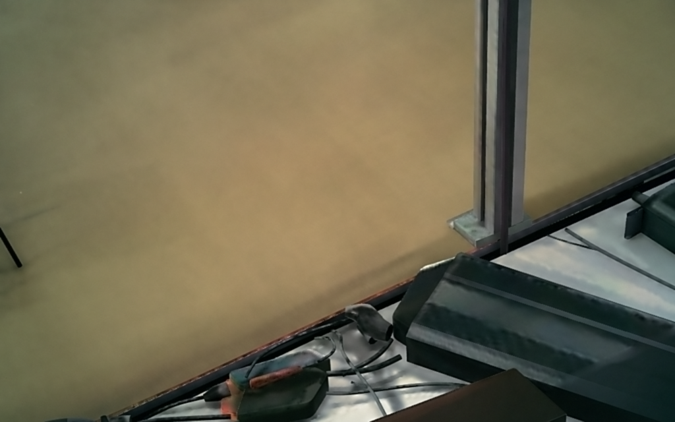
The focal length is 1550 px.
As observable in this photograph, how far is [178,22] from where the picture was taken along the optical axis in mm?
1917

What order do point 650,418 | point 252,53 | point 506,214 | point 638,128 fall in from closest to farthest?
1. point 650,418
2. point 506,214
3. point 638,128
4. point 252,53

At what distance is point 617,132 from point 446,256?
0.879ft

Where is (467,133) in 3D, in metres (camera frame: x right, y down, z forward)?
(0.146, -0.087, 1.741)

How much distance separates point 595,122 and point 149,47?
1.791 feet

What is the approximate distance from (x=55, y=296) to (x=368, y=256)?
1.069ft

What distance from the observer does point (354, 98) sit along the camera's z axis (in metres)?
1.795

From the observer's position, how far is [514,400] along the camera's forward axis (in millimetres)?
1389

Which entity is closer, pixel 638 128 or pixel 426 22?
pixel 638 128

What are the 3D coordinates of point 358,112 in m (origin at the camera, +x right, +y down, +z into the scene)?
(0.025, -0.113, 1.778)

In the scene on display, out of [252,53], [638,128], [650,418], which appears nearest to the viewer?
[650,418]

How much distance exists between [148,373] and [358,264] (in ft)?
0.810

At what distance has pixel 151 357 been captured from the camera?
153.3 centimetres

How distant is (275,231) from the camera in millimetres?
1649

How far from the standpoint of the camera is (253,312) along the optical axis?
156.8cm

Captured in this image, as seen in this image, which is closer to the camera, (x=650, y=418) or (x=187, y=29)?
(x=650, y=418)

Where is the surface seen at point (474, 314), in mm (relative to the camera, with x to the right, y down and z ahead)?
(133, 101, 1507)

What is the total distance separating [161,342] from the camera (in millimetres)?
1546

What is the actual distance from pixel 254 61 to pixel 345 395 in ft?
1.720

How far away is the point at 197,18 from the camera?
1.921 metres

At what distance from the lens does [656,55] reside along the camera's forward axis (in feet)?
5.968

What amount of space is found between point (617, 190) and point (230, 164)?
1.397 feet

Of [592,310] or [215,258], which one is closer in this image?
[592,310]
